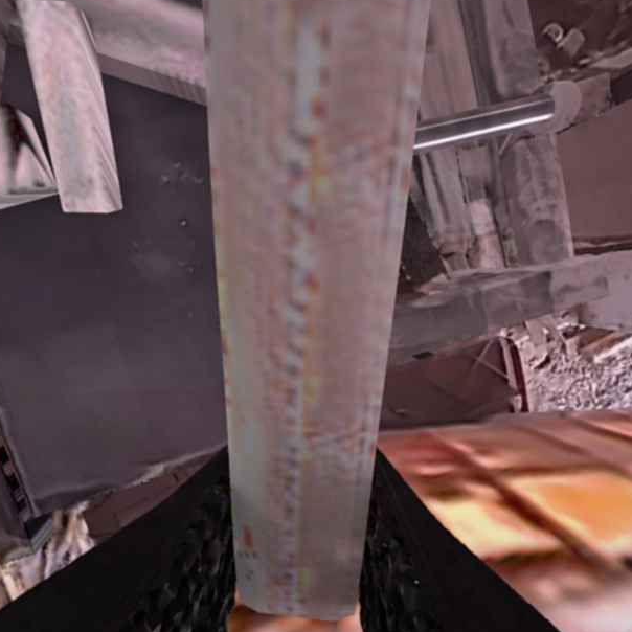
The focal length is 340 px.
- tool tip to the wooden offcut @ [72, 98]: 24.1cm.
